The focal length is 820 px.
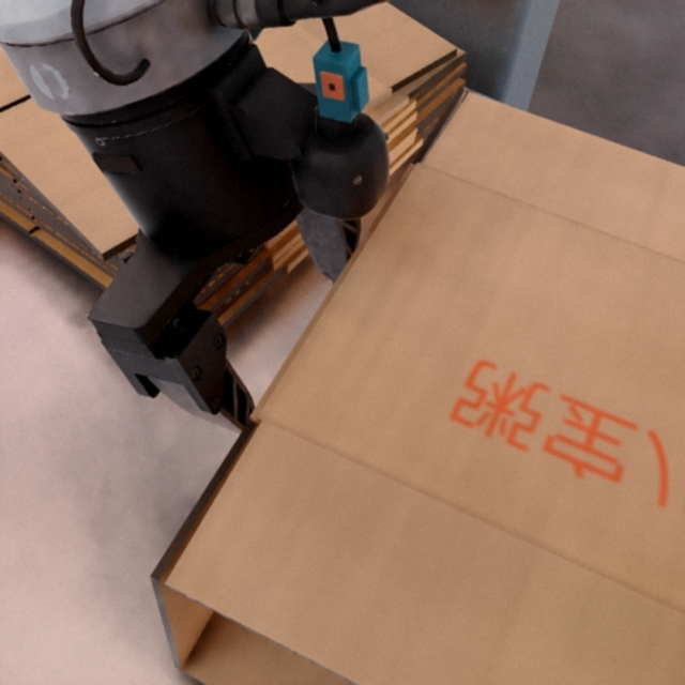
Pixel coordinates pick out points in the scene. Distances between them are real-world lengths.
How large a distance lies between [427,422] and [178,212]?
0.110 meters

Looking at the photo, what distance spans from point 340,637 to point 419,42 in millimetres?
396

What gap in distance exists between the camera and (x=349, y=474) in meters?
0.267

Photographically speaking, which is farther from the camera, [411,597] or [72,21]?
[411,597]

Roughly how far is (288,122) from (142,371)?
0.342 feet

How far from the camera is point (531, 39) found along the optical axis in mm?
653

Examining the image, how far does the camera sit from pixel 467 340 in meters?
0.300

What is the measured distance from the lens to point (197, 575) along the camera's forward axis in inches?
9.79

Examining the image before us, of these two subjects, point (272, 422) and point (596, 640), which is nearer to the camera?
point (596, 640)

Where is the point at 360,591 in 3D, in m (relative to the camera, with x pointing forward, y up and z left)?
(0.248, -0.075, -0.005)

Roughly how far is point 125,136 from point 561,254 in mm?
174

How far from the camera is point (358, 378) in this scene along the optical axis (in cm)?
28.8

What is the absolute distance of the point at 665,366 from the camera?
0.299m

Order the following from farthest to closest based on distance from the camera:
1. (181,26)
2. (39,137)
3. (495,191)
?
(39,137) > (495,191) > (181,26)

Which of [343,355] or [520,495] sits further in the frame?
[343,355]

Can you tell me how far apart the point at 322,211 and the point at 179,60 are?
6.5 cm

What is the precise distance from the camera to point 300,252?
18.75 inches

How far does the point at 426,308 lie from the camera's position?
308mm

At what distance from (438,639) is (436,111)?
0.384 m

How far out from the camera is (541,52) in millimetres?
706

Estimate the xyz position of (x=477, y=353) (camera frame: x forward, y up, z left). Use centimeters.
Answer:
(29.7, -0.4, -4.9)

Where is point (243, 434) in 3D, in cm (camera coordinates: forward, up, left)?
(27.7, -3.1, 3.3)

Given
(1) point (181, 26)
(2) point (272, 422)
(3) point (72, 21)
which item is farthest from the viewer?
(2) point (272, 422)
